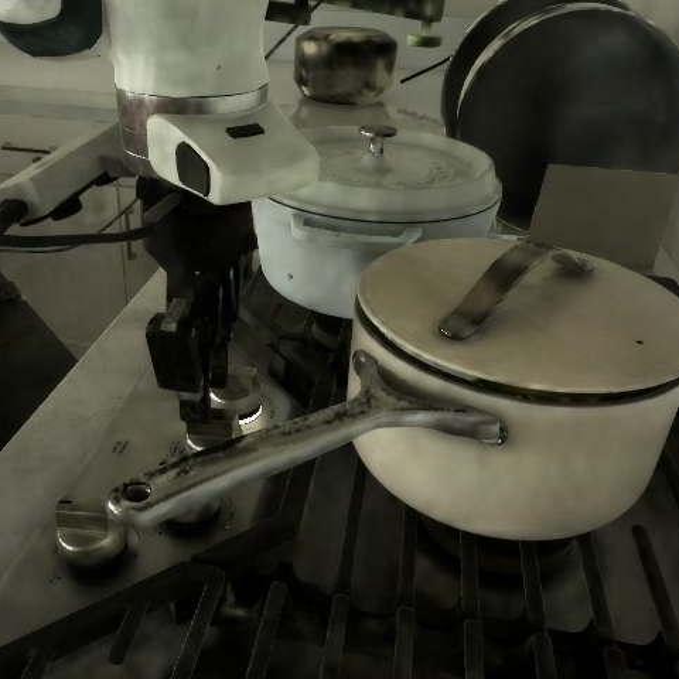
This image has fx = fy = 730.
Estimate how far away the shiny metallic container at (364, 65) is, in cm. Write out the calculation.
True size ≈ 24.1 cm
Opposite edges: (294, 65), (396, 65)
Size in pixels = 396 - 294 = 102 px
Distance = focal length · true size / size in pixels = 730 · 24.1 / 102 = 172.5 cm
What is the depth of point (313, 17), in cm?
222.8
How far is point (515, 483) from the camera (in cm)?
39.1
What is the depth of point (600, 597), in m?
0.403
